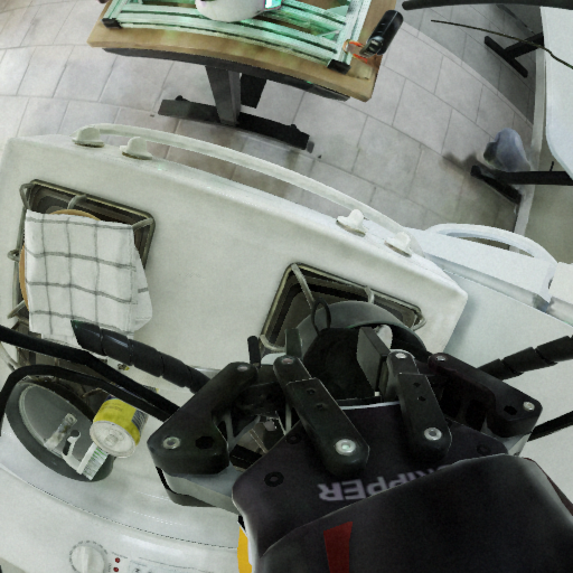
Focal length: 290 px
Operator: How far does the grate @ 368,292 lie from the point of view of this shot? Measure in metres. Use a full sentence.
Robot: Relative to the camera, the grate @ 368,292 sits at a depth of 0.365 m.
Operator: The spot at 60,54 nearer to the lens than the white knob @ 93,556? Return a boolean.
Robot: False
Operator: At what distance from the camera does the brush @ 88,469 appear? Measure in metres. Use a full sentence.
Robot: The depth of the brush @ 88,469 is 0.319 m.
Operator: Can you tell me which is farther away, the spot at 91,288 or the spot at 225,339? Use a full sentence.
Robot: Depth comparison of the spot at 91,288 and the spot at 225,339: the farther is the spot at 225,339.
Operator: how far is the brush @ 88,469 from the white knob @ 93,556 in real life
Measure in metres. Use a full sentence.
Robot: Between the white knob @ 93,556 and the brush @ 88,469, the distance is 0.149 m.
